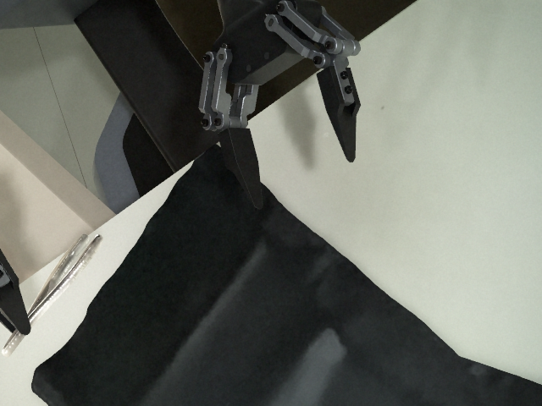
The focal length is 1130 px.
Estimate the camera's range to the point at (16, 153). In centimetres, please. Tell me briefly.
That's 119.5 cm.
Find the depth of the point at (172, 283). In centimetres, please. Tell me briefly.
I'd estimate 93.3 cm.
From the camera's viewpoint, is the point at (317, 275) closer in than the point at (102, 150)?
Yep.
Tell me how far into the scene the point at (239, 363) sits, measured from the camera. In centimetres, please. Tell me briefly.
86.2 cm from the camera.
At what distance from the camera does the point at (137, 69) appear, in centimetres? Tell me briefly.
158.5 cm.
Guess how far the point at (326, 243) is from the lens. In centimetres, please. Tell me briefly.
The point at (326, 243) sits about 87.5 cm away.
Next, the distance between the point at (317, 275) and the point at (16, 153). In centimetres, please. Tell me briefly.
I'd say 46.4 cm.
